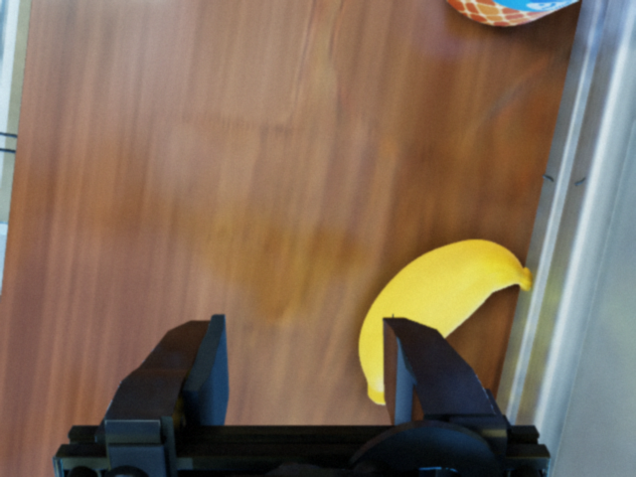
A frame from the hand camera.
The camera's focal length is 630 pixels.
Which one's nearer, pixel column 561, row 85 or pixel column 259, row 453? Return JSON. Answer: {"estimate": "pixel column 259, row 453"}
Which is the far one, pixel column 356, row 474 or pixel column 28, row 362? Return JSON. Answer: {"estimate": "pixel column 28, row 362"}
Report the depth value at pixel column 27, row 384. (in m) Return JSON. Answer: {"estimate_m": 0.249}
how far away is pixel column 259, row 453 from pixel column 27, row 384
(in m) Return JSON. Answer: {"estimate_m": 0.161}
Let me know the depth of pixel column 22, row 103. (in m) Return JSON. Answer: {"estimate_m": 0.233}
